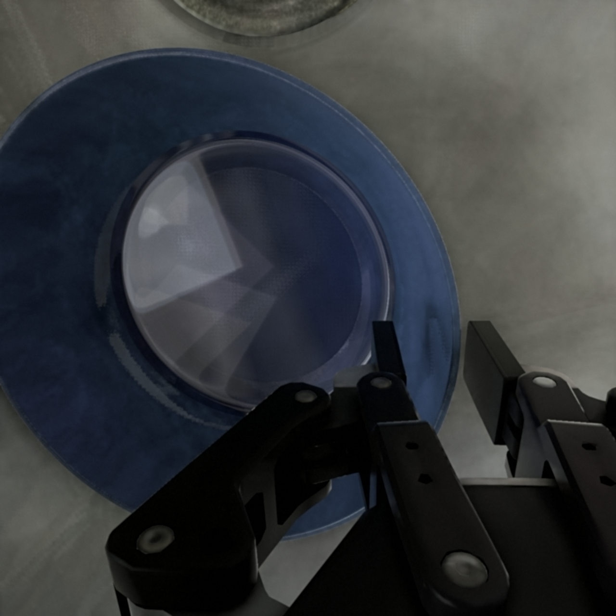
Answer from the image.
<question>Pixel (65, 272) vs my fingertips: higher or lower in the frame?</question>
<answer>In the frame, pixel (65, 272) appears higher than the fingertips.</answer>
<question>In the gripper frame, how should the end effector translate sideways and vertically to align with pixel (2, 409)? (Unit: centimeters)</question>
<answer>It's 16.7 centimeters to the left and 4.3 centimeters down in the gripper's frame.</answer>
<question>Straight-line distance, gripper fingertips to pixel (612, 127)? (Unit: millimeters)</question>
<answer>About 103 millimeters.</answer>
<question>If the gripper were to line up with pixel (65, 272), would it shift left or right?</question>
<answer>Left for pixel (65, 272).</answer>
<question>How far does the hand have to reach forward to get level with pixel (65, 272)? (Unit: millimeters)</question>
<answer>Around 47 millimeters to go.</answer>
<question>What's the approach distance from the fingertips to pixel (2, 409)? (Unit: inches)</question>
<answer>Looks like 0.8 inches.</answer>
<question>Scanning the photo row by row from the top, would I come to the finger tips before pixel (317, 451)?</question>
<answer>Yes.</answer>
